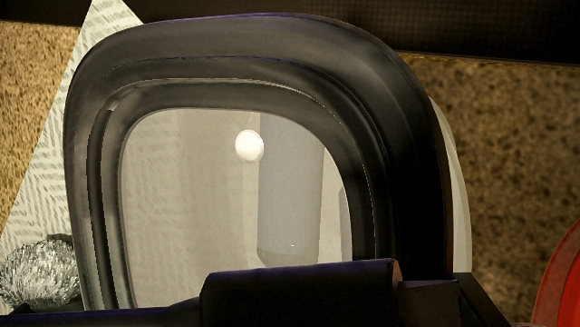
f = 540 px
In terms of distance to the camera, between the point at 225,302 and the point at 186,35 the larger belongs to the point at 186,35.
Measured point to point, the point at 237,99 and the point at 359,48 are five centimetres apart.
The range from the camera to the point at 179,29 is nineteen centimetres.
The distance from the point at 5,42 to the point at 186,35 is thirty-one centimetres.
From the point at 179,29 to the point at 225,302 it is thirteen centimetres.
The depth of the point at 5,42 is forty-two centimetres.
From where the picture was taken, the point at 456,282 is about six centimetres away.
